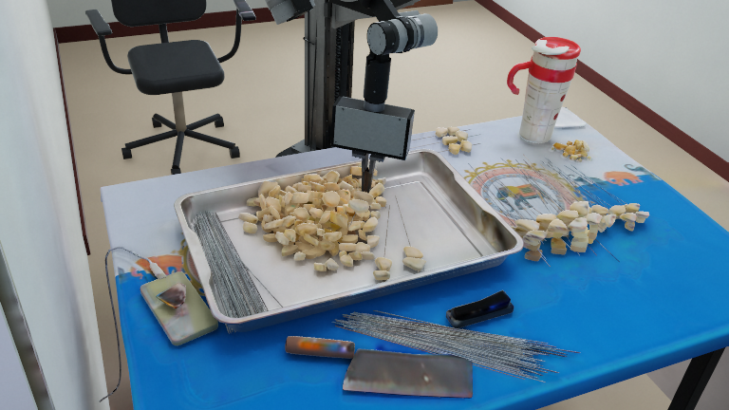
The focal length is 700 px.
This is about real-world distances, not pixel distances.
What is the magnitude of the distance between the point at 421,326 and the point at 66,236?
3.061 feet

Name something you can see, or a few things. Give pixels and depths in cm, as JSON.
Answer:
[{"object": "chair", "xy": [153, 65], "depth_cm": 275.5}, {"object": "cleaver", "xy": [363, 371], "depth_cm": 112.0}, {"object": "pale green phone", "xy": [195, 318], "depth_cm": 118.5}, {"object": "steel tray", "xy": [446, 222], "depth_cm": 145.4}]

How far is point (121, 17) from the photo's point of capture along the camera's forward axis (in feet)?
9.378

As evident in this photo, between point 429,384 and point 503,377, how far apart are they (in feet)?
0.408

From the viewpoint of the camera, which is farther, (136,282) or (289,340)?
(136,282)

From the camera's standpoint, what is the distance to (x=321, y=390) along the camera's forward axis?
3.593 feet

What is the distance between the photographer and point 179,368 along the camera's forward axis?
3.664 ft

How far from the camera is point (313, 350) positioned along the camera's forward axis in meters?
1.135

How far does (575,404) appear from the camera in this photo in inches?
81.89

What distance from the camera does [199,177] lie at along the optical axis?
1.554 m

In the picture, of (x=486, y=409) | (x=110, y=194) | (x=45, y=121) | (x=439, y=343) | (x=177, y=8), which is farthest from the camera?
(x=177, y=8)

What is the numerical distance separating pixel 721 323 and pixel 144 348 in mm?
1006

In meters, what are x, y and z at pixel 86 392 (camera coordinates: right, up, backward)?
(-0.532, -0.359, -1.346)

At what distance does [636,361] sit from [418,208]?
20.82 inches

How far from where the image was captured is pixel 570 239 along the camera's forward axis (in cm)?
143.6

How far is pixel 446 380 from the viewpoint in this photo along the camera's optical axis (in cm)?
111.9

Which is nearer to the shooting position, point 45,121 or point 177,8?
point 45,121

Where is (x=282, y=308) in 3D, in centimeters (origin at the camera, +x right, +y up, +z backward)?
(-13.5, -17.1, -115.6)
